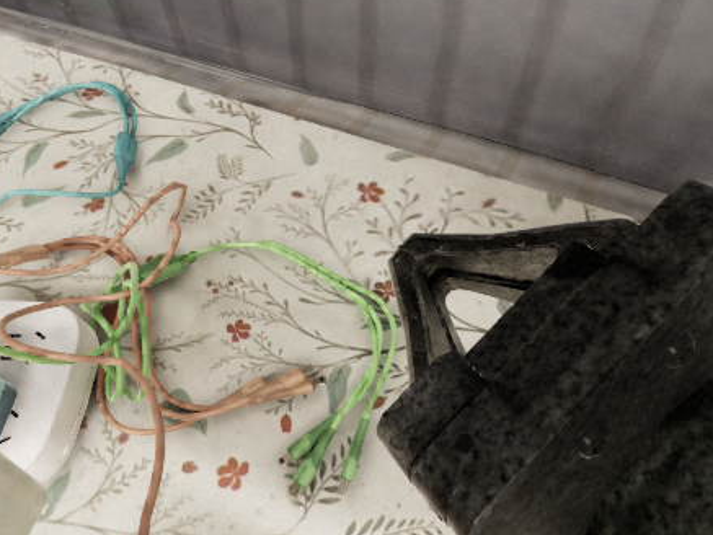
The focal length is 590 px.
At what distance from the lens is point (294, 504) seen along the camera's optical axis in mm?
301

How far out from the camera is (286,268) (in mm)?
370

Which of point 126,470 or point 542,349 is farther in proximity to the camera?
point 126,470

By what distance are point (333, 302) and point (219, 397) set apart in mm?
85

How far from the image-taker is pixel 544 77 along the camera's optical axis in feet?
1.193

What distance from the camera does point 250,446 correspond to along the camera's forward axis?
0.317m

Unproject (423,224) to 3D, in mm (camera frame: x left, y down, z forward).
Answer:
(-44, -28, 378)

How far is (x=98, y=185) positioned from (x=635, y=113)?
35.9 cm

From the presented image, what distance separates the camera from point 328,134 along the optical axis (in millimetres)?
422

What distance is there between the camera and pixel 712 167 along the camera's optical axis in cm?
36.1

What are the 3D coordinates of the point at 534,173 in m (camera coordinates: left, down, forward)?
(-0.123, -0.065, 0.401)

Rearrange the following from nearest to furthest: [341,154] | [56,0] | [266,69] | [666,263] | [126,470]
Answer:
1. [666,263]
2. [126,470]
3. [341,154]
4. [266,69]
5. [56,0]

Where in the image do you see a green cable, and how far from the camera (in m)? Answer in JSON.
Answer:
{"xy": [349, 468], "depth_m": 0.297}

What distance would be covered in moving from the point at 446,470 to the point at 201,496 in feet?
0.843

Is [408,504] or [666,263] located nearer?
[666,263]

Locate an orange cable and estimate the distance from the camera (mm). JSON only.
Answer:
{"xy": [287, 385], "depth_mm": 320}

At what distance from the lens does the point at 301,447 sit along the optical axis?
1.001ft

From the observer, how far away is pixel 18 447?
29.5 centimetres

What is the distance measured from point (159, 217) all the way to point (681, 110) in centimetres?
33.5
